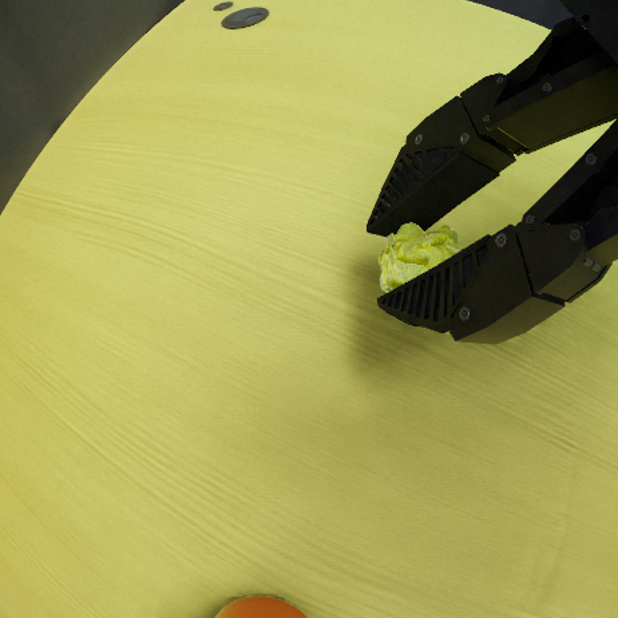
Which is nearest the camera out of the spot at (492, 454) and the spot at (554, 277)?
the spot at (554, 277)
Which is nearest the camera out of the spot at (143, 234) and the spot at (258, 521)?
the spot at (258, 521)
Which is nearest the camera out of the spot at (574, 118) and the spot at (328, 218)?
the spot at (574, 118)
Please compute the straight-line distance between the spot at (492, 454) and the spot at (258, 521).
5.6 inches
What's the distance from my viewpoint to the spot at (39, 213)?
11.5 inches
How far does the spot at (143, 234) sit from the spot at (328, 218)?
5.5 inches
